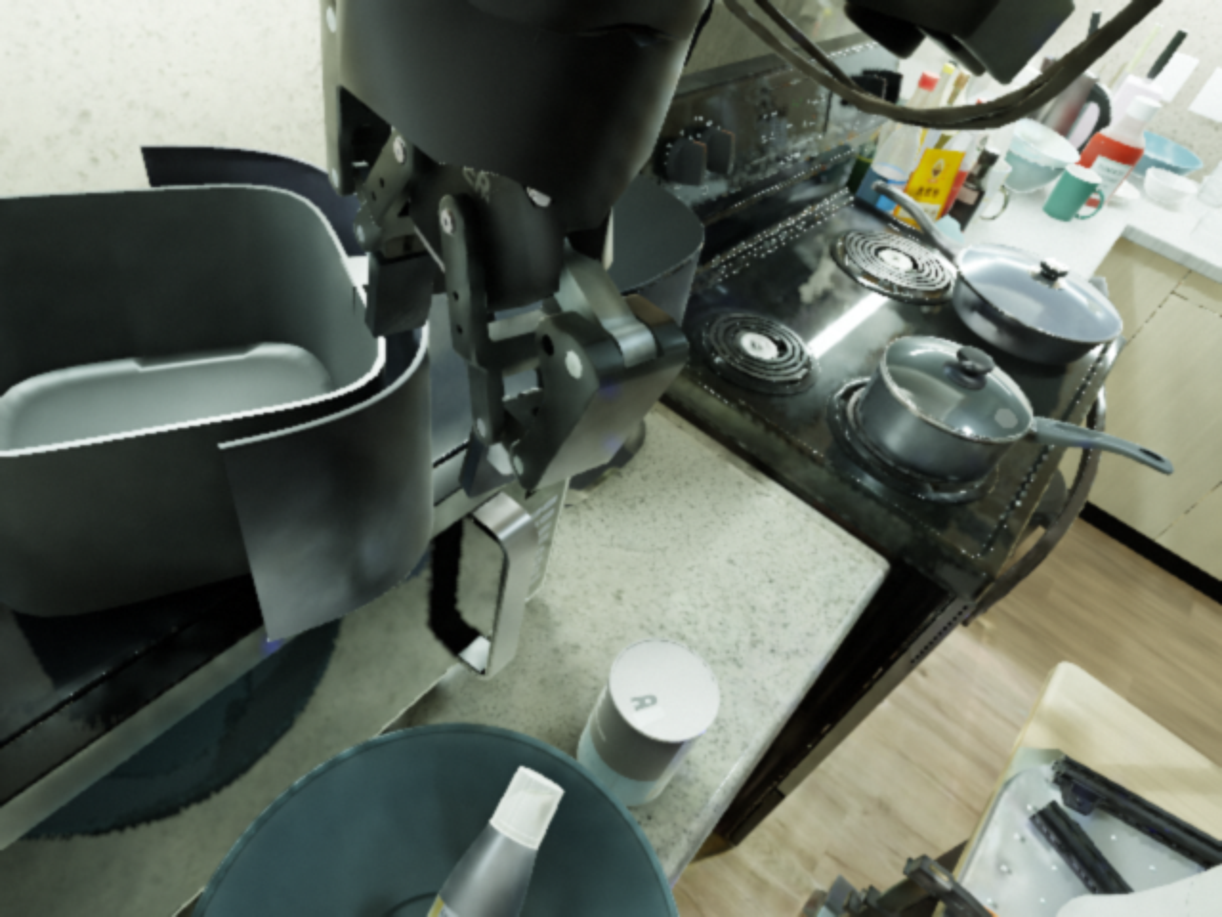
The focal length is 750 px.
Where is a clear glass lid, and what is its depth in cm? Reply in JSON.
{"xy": [999, 407], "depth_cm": 89.0}
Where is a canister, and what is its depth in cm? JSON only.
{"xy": [642, 684], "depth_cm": 57.8}
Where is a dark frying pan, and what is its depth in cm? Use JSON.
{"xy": [1001, 329], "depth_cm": 115.0}
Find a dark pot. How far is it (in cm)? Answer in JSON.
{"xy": [925, 446], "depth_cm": 89.5}
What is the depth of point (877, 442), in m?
0.941
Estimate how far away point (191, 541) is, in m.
0.365
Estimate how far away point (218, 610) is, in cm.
39.9
